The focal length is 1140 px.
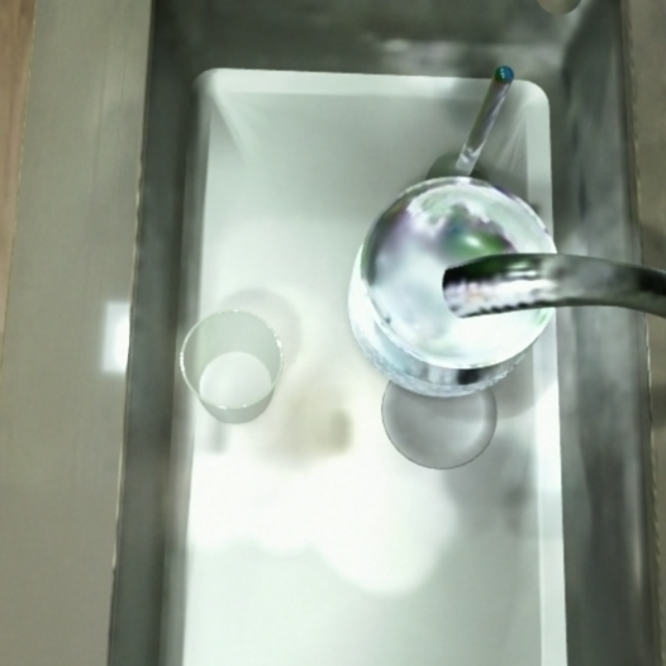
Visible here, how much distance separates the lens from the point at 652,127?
93.0cm

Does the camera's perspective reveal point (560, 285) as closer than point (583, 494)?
Yes

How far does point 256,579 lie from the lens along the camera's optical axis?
1.048 m

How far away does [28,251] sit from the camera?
0.876 m

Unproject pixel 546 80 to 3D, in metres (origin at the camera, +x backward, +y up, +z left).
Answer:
(-1.168, 0.258, -0.218)

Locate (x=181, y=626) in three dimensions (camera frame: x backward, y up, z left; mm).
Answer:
(-1033, -265, 137)

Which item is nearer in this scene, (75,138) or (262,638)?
(75,138)

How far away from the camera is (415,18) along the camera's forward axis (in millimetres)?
1085

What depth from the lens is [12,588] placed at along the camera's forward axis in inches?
32.01

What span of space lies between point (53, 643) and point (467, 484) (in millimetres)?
432

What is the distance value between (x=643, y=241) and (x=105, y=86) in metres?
0.445

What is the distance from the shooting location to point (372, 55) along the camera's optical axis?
115.0 cm

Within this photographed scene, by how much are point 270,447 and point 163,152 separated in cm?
29.1

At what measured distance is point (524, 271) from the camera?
0.697 metres

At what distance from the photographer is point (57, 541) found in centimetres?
82.3

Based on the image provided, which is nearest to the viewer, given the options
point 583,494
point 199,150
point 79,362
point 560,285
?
point 560,285

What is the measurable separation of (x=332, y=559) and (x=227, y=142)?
1.399 ft
